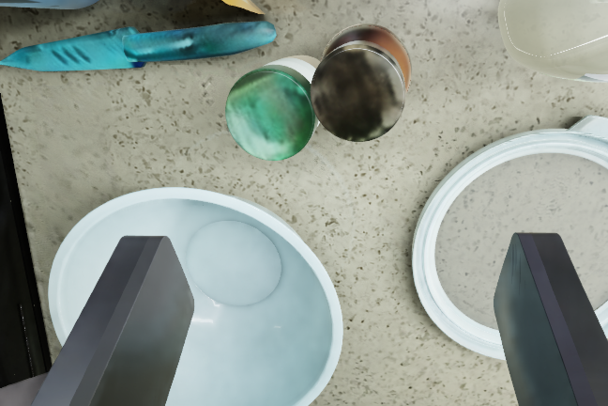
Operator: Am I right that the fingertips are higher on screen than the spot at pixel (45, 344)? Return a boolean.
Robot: True.
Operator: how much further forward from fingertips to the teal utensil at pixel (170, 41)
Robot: Something like 22.5 cm.
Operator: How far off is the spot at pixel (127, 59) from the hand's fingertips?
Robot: Around 27.5 cm to the spot at pixel (127, 59).
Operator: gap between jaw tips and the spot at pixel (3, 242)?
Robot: It measures 35.8 cm.
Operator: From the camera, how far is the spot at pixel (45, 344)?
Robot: About 39.6 cm from the camera.
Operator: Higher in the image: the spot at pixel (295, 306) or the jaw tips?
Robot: The jaw tips are higher in the image.
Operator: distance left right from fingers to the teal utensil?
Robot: Best guess: 11.8 cm left.
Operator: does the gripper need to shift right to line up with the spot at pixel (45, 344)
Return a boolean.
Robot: False
